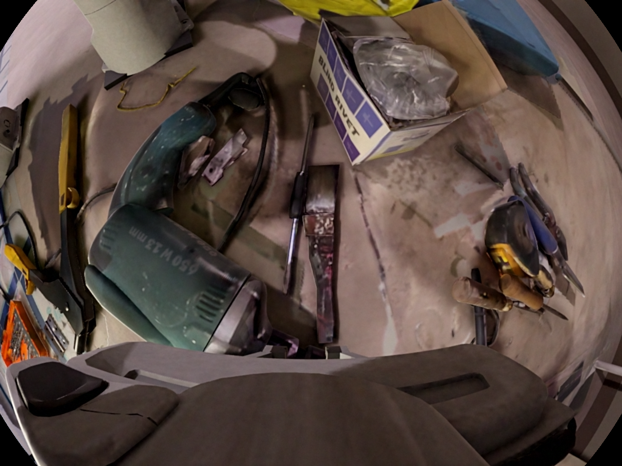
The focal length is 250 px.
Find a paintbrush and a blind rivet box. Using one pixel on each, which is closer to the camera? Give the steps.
Paintbrush: pixel (327, 184), depth ≈ 28.4 cm
Blind rivet box: pixel (438, 24), depth ≈ 20.5 cm
Depths: 20.5 < 28.4
Answer: blind rivet box
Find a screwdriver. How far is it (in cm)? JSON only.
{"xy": [298, 187], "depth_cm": 27.6}
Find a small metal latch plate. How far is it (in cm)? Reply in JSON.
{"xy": [235, 145], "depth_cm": 28.2}
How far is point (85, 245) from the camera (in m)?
0.25
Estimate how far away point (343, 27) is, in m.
0.19
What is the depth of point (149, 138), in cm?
23.0
